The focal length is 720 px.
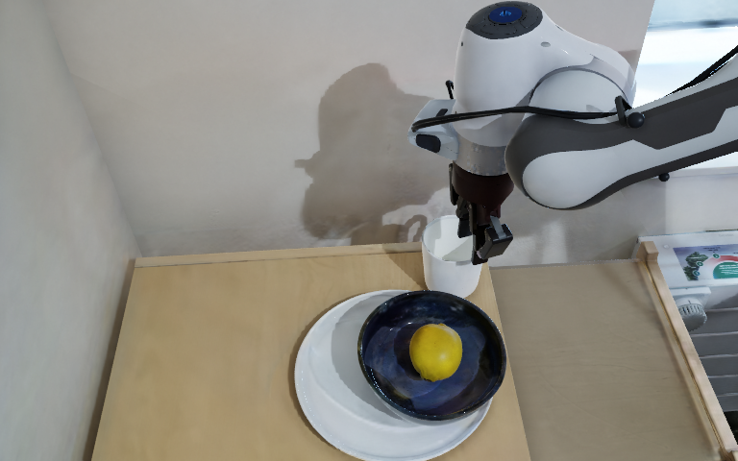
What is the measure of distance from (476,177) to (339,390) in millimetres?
342

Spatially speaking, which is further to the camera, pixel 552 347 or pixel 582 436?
pixel 552 347

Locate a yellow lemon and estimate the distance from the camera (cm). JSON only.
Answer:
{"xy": [435, 357], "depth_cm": 89.1}

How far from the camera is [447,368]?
2.935 feet

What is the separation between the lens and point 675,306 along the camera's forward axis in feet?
3.515

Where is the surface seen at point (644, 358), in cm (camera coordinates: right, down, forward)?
(39.0, 18.2, 101.7)

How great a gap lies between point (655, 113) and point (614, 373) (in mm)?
530

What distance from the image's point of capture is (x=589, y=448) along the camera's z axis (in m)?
0.927

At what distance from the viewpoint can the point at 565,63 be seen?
674mm

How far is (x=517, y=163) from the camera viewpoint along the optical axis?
25.42 inches

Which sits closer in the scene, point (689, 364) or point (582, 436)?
point (582, 436)

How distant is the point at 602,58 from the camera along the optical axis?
0.679 m

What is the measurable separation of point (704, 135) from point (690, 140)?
0.036ft

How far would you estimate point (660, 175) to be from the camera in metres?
0.608

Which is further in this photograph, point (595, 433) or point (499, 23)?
point (595, 433)

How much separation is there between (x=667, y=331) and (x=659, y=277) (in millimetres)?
100

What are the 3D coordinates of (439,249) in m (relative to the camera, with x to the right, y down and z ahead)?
(0.105, 0.028, 1.067)

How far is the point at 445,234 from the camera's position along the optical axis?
105.2 centimetres
